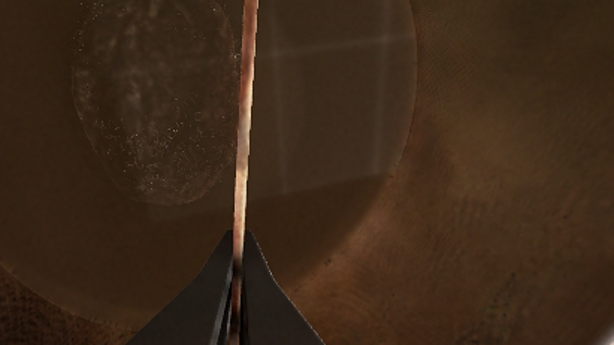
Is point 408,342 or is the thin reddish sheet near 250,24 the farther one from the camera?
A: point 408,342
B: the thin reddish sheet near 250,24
A

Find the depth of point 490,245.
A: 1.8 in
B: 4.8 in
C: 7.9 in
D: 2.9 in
B

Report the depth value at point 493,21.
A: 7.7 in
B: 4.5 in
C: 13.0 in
B

